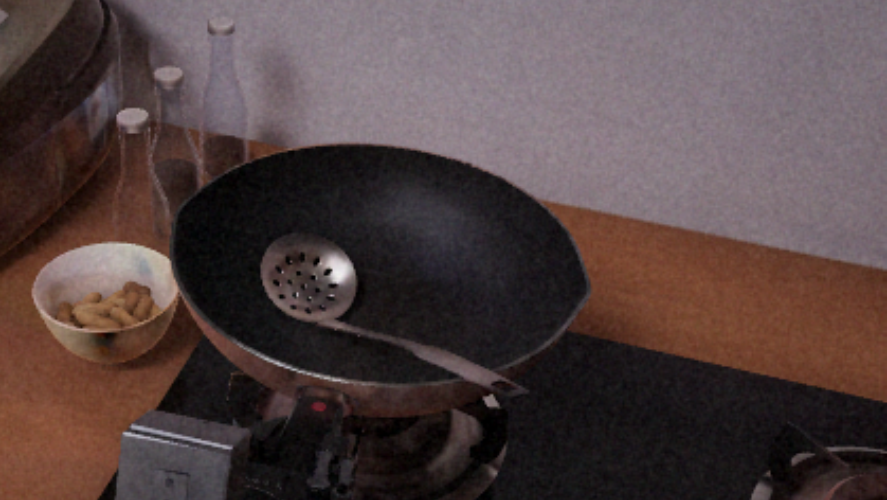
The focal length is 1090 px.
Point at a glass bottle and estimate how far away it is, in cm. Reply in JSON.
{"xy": [225, 96], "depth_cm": 106.8}
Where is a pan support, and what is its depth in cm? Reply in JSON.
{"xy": [481, 452], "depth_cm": 82.3}
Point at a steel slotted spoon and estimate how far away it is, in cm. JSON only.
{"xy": [327, 257], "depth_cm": 83.6}
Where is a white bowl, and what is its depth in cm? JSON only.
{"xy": [115, 259], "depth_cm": 93.6}
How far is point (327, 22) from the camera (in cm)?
108.8
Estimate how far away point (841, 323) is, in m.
1.00
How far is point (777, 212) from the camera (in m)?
1.07
